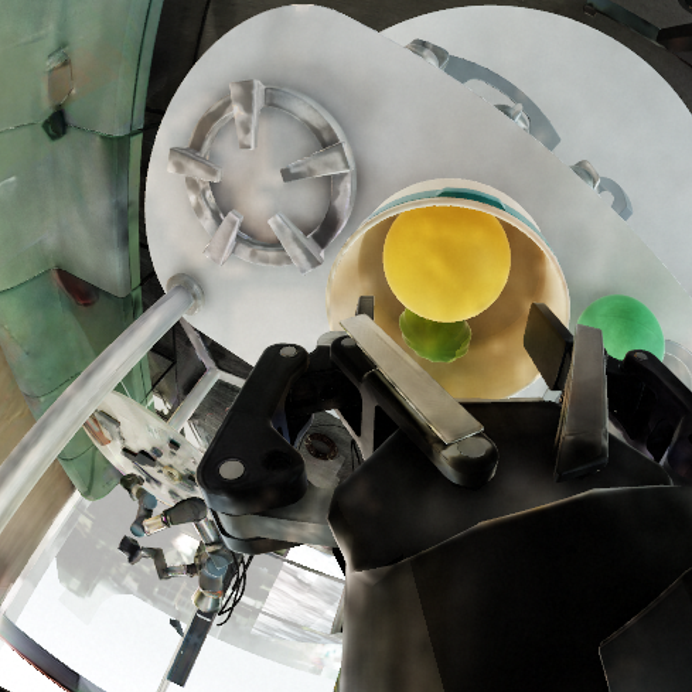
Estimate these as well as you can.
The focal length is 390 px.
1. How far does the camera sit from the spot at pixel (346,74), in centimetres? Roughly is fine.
20 centimetres
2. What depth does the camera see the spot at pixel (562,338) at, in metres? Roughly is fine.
0.13 metres
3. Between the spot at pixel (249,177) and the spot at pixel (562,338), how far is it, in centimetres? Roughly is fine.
23 centimetres
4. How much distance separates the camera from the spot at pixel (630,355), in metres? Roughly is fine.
0.11 metres
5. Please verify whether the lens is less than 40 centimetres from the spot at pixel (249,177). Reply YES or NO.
YES
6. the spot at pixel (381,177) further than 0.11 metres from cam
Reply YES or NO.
YES
